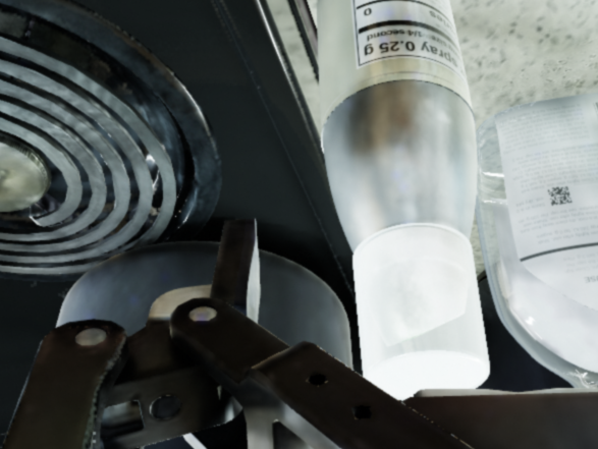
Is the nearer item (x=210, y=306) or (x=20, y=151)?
(x=210, y=306)

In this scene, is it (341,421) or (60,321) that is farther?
(60,321)

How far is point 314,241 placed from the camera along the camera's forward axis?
411 mm

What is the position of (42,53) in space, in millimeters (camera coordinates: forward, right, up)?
(279, -105, 70)

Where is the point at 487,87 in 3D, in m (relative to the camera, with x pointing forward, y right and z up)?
(0.378, 0.105, 0.077)

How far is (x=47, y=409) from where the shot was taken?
97mm

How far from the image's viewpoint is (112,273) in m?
0.37

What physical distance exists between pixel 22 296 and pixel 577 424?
1.429 ft

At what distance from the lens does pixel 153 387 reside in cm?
11.4

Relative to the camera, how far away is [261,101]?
0.32 metres

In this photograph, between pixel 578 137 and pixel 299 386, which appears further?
pixel 578 137

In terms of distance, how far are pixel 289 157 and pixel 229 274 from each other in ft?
0.68

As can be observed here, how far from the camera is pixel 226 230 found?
15.2 centimetres

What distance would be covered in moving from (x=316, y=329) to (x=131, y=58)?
17.1cm

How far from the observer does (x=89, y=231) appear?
385mm

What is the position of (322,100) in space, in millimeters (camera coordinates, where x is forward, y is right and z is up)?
(237, 8, 43)

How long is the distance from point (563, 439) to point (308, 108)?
0.763ft

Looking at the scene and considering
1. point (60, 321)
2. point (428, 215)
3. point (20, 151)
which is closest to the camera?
point (428, 215)

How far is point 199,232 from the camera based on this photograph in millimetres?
403

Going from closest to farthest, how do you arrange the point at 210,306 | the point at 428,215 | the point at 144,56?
1. the point at 210,306
2. the point at 428,215
3. the point at 144,56

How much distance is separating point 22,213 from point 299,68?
225 mm

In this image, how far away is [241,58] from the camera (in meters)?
0.29
